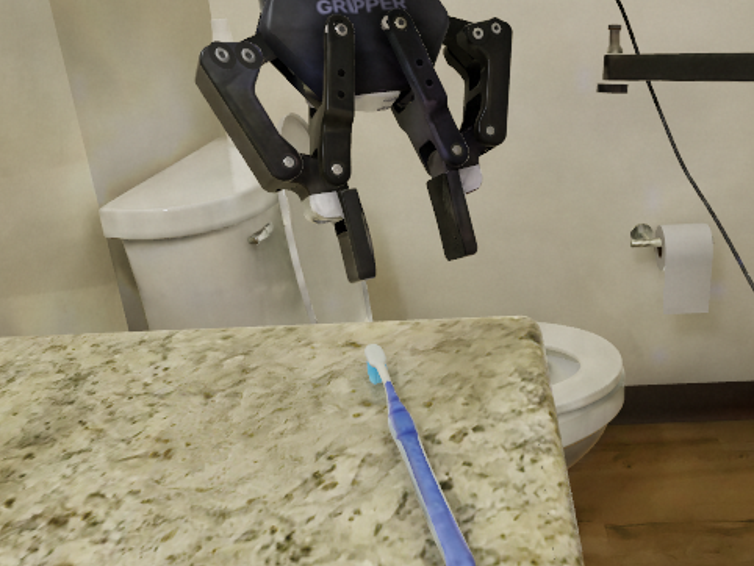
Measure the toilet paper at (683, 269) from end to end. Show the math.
Real size ≈ 19.6 cm
Edge pixels: (683, 223), (683, 313)
Size in pixels = 313 - 223 = 90 px
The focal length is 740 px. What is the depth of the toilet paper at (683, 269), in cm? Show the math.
Distance = focal length · real size / size in pixels = 740 · 19.6 / 90 = 161.2 cm
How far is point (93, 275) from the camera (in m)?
1.01
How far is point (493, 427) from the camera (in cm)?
37.2
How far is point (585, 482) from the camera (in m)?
1.62
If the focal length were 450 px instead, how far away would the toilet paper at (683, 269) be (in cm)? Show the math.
Distance = focal length · real size / size in pixels = 450 · 19.6 / 90 = 98.0 cm
